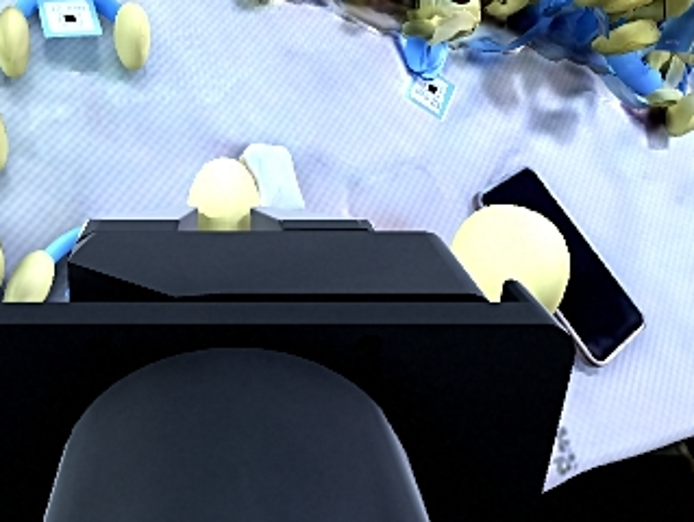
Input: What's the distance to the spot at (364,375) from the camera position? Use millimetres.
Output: 101
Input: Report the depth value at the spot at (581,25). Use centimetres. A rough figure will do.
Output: 61
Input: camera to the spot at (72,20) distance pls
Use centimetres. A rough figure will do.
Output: 41
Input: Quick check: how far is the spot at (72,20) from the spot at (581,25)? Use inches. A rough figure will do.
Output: 18
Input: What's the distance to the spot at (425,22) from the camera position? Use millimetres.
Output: 569
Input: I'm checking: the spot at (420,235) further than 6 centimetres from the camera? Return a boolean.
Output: True
